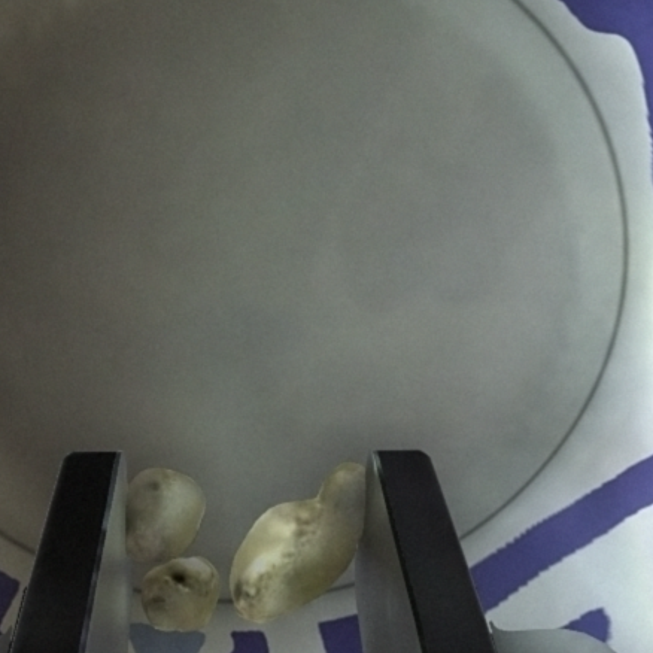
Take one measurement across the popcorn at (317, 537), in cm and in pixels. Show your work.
Actual span ≈ 1.8 cm
Edge pixels: (231, 592), (365, 508)
Span in pixels = sqrt((365 - 231)^2 + (592 - 508)^2) = 158 px
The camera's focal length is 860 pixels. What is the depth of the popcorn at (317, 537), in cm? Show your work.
Distance = focal length * actual span / span in pixels = 860 * 1.8 / 158 = 9.8 cm
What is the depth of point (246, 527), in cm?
12.5
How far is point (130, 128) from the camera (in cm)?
9.4
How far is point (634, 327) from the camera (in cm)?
10.4
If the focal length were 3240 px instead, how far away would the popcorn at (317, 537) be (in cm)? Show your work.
Distance = focal length * actual span / span in pixels = 3240 * 1.8 / 158 = 36.9 cm
